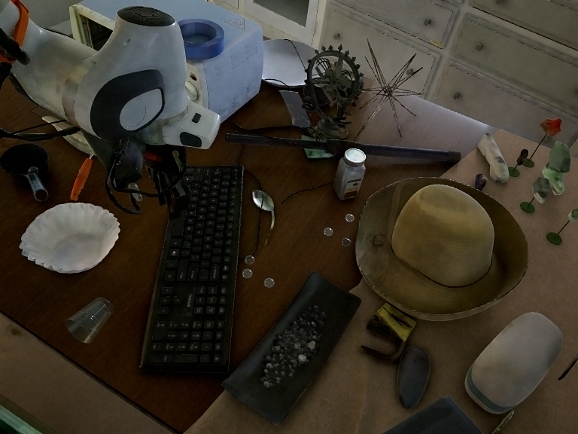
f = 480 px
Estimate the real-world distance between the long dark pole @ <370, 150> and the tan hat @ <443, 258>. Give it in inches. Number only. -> 14.1
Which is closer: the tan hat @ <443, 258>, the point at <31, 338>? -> tan hat @ <443, 258>
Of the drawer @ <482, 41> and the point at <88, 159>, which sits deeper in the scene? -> drawer @ <482, 41>
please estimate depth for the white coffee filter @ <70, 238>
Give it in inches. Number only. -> 34.9
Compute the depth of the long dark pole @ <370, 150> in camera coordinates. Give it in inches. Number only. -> 42.8
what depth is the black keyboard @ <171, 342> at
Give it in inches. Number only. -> 30.2
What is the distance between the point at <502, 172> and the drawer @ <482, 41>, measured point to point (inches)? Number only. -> 49.1
